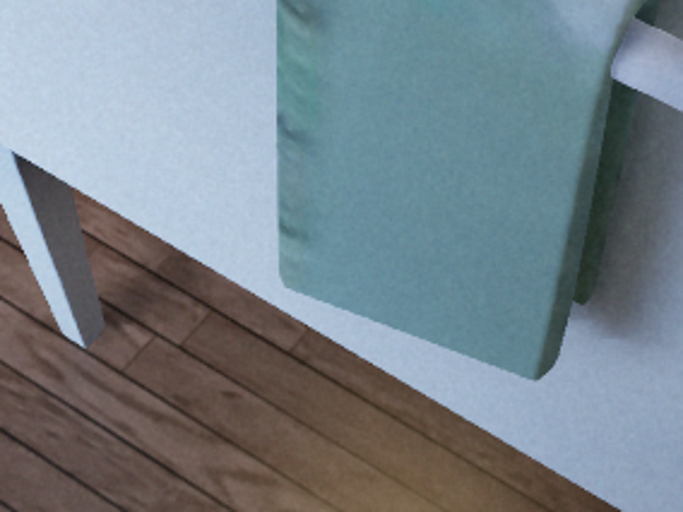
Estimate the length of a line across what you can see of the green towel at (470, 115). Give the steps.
Real size ≈ 16.1 cm
Edge pixels: (277, 71), (624, 150)
Size in pixels = √((624 − 277)² + (150 − 71)²) = 356 px
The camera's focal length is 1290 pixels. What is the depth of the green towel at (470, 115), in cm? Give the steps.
Distance = focal length × real size ÷ size in pixels = 1290 × 16.1 ÷ 356 = 58.3 cm
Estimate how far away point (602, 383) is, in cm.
77.2
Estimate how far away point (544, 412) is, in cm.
83.7
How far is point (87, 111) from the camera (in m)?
0.892
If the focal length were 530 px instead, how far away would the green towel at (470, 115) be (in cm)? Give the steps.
Distance = focal length × real size ÷ size in pixels = 530 × 16.1 ÷ 356 = 24.0 cm
